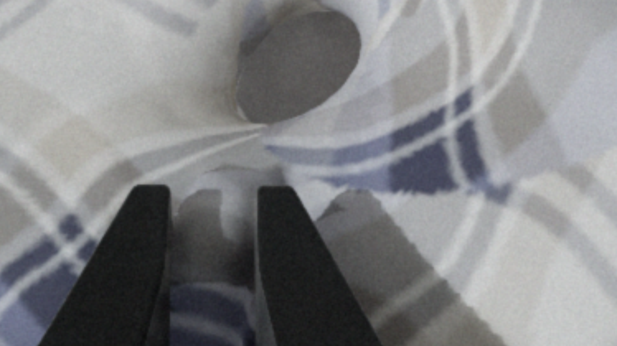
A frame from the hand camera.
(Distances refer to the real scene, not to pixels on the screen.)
the spot at pixel (304, 246) ↔ the spot at pixel (266, 231) distance - 0.2 in
Euclidean the spot at pixel (444, 200)–the spot at pixel (367, 140) - 0.6 in
estimated 3D distance, the spot at pixel (193, 313) to the spot at pixel (210, 252) - 0.3 in
distance camera to the spot at pixel (479, 172) - 5.7 in
the spot at pixel (444, 200) distance from lens - 5.8 in
front-most of the spot at pixel (304, 246), the spot at pixel (367, 140) - the spot at pixel (304, 246)
camera range to the spot at pixel (210, 252) - 5.4 in
